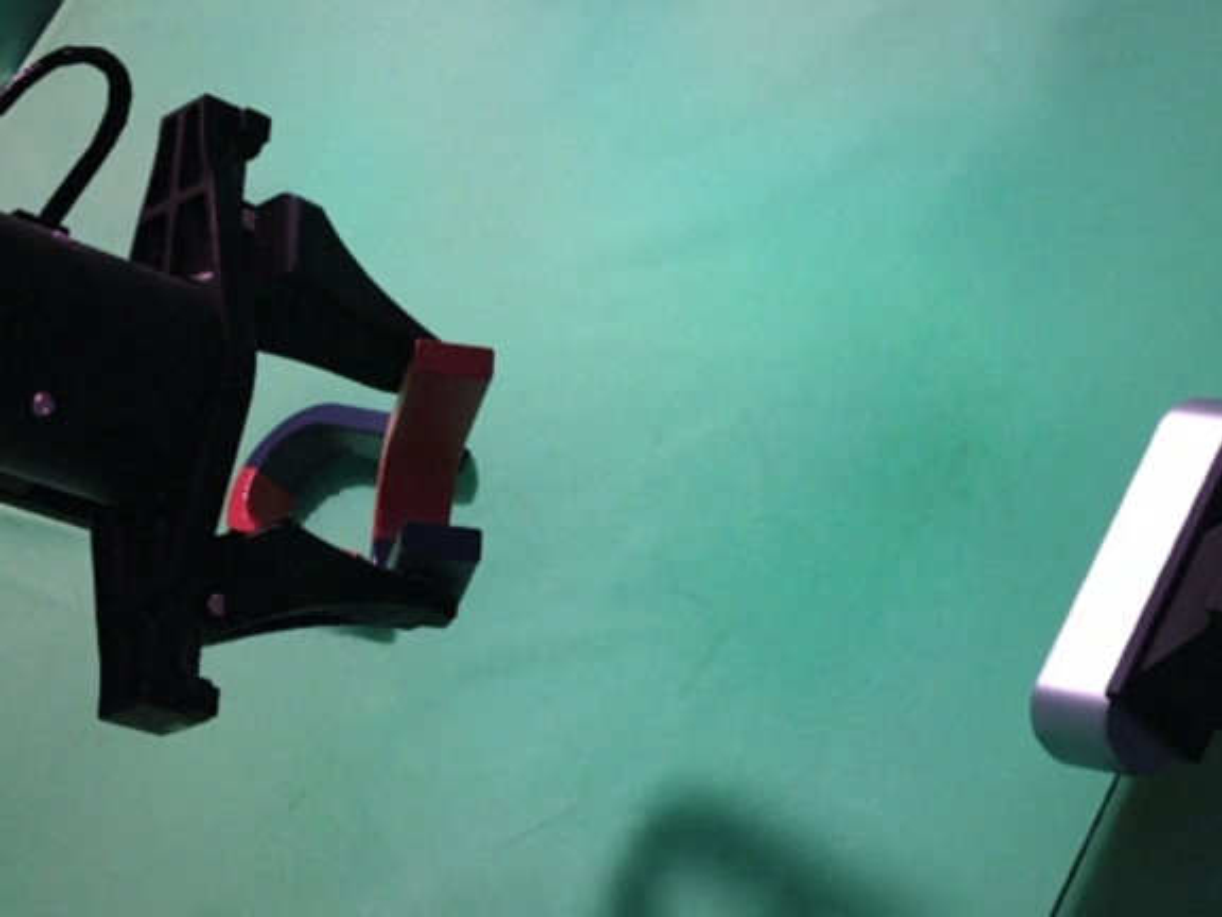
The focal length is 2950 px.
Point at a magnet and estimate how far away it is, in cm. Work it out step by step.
Position in the image: (444, 412)
Edge pixels: (422, 578), (448, 342)
Apparent span = sqrt((448 - 422)^2 + (578 - 342)^2) = 237 px
Actual span ≈ 6.1 cm
Distance = focal length * actual span / apparent span = 2950 * 6.1 / 237 = 75.9 cm
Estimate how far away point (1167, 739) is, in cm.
61.9
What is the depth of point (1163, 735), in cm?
61.8
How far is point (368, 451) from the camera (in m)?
0.970
